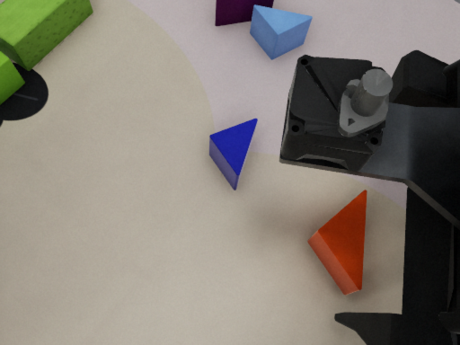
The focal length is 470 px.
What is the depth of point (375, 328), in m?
0.18
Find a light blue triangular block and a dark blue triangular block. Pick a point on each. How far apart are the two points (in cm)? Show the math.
Light blue triangular block: pixel (275, 27), depth ≈ 28.8 cm
Dark blue triangular block: pixel (230, 145), depth ≈ 26.0 cm
Offset in the image plane ≈ 7.9 cm
Depth offset = 28.8 - 26.0 = 2.8 cm
Straight-line distance = sqrt(offset in the image plane^2 + depth offset^2) = sqrt(7.9^2 + 2.8^2) = 8.4 cm
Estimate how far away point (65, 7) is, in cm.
29.1
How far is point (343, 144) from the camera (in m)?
0.12
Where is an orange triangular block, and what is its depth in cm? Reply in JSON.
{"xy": [330, 247], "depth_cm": 24.3}
